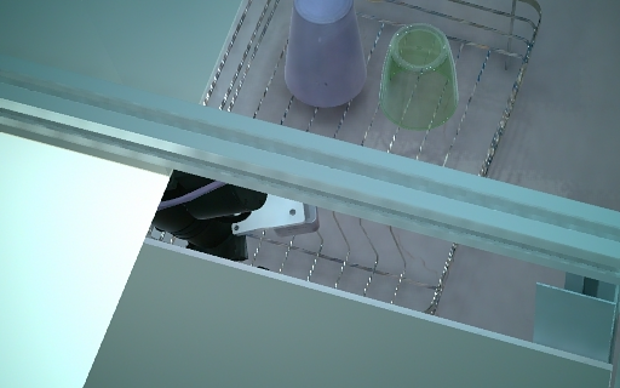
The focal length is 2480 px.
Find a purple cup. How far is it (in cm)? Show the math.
Pixel: (321, 61)
Endpoints: (287, 53), (362, 53)
Size in the image = 362 − 287 = 75 px
Real size ≈ 7.9 cm
Distance from the camera = focal length × real size / size in the image = 2480 × 7.9 / 75 = 261.2 cm
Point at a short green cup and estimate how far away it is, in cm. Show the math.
Pixel: (409, 58)
Endpoints: (418, 23), (418, 130)
Size in the image = 130 − 23 = 107 px
Real size ≈ 11.5 cm
Distance from the camera = focal length × real size / size in the image = 2480 × 11.5 / 107 = 266.5 cm
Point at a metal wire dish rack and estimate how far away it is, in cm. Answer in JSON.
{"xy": [495, 142], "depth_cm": 252.2}
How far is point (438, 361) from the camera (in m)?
1.49
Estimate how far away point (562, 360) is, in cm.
143.9
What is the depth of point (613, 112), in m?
2.64
